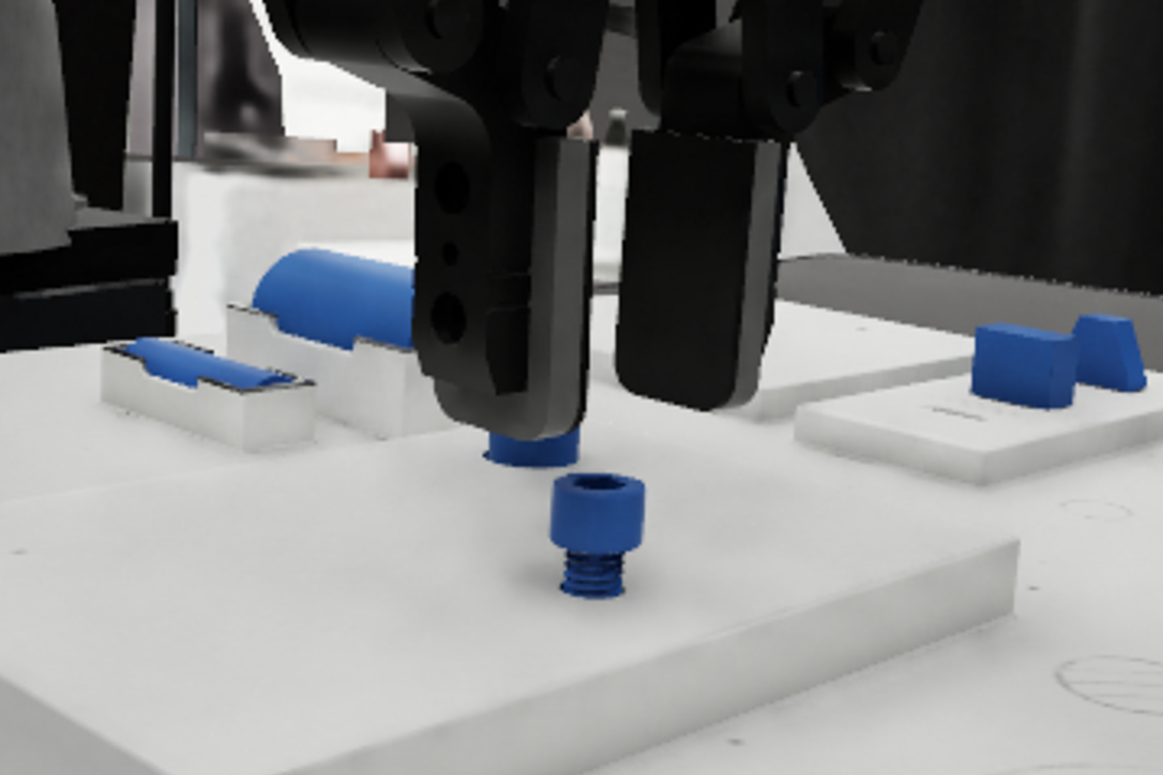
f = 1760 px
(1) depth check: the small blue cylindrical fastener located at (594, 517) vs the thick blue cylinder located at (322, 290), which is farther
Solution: When the small blue cylindrical fastener located at (594, 517) and the thick blue cylinder located at (322, 290) are compared by camera distance, the farther is the thick blue cylinder.
